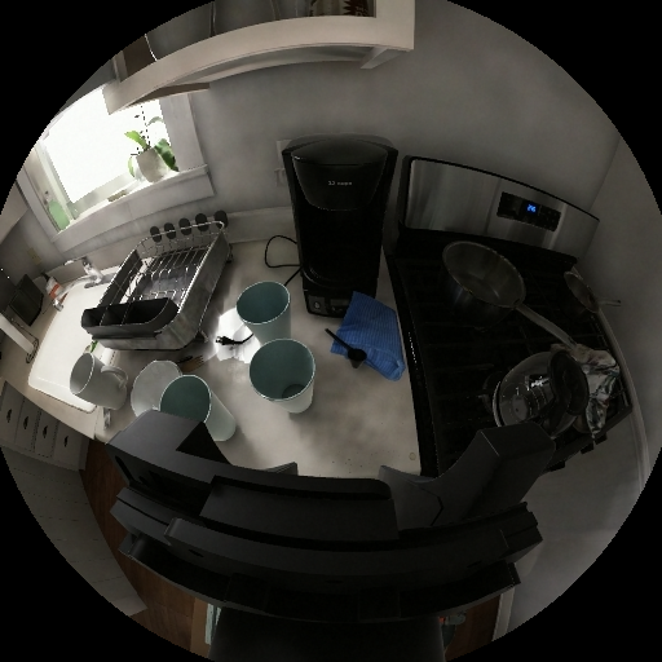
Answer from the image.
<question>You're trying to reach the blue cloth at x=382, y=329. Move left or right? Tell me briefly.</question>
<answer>Right, as far as I can tell.</answer>
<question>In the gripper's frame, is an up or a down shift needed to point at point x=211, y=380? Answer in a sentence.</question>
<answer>For pointing at point x=211, y=380, the required vertical shift in the gripper frame is down.</answer>
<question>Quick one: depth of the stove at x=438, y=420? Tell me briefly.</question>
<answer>Depth: 0.345 metres.</answer>
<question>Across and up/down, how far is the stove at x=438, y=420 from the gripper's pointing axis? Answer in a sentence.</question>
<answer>The gripper should go 0.159 metres right and 0.115 metres down.</answer>
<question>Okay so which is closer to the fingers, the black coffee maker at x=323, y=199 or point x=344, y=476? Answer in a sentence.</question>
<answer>Point x=344, y=476 is nearer.</answer>
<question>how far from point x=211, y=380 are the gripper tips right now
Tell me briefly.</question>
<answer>Looks like 0.380 metres.</answer>
